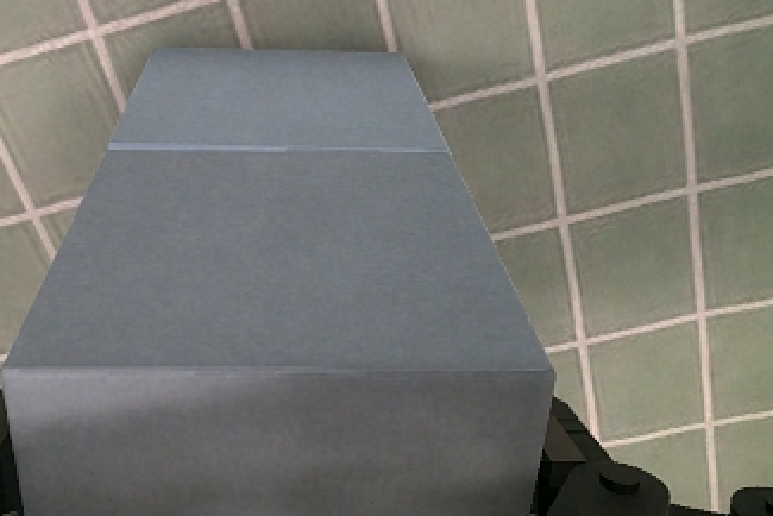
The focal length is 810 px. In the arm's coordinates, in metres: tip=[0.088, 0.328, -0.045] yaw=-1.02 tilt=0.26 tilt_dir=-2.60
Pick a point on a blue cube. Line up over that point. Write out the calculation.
Blue cube: pixel (355, 112)
Spot straight below the gripper: (272, 307)
Offset right in the image: about 0.019 m
Offset up in the image: about 0.039 m
Image right, in the arm's axes = (cos(yaw), sin(yaw)) = (cos(-1.02), sin(-1.02)) = (0.523, -0.852)
Image up, in the arm's axes = (-sin(yaw), cos(yaw)) = (0.852, 0.523)
Move = offset right * image right + offset up * image up = 0.019 * (0.523, -0.852) + 0.039 * (0.852, 0.523) = (0.043, 0.004) m
New position = tip + move = (0.088, 0.328) + (0.043, 0.004) = (0.131, 0.332) m
Distance to move = sqrt(0.043^2 + 0.004^2) = 0.043 m
Already lined up (within 0.02 m)? 0.043 >= 0.02, so no
